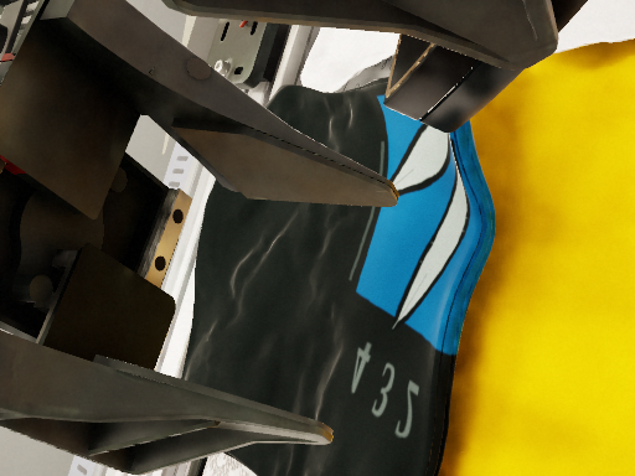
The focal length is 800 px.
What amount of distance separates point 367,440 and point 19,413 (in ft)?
0.620

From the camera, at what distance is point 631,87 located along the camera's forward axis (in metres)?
0.333

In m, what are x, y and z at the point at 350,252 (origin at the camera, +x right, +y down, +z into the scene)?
(0.018, 0.008, 0.434)

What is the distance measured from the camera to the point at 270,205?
512mm

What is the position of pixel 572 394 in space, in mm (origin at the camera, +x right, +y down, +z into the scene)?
(100, 62, 315)

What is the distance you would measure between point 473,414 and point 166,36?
0.201 m

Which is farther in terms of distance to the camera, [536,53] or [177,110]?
[177,110]

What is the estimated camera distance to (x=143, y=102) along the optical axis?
0.888ft

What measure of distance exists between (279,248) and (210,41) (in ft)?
0.731

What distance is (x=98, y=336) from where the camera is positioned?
266 millimetres

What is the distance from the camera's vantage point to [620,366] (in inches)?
11.94

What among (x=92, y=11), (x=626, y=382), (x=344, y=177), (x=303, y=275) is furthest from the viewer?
(x=303, y=275)

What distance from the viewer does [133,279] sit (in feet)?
0.916

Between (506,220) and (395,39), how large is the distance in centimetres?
15.0

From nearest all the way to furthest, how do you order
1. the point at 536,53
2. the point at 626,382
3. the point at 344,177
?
the point at 536,53, the point at 344,177, the point at 626,382

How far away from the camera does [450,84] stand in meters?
0.188

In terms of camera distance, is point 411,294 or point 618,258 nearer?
point 618,258

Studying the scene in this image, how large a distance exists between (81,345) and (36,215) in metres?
0.045

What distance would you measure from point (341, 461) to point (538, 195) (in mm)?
153

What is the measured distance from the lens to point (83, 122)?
0.848 ft

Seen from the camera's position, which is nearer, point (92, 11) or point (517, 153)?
point (92, 11)

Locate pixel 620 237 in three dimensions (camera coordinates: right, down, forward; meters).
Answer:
(0.122, 0.000, 0.323)

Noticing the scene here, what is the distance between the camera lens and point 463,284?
343 millimetres
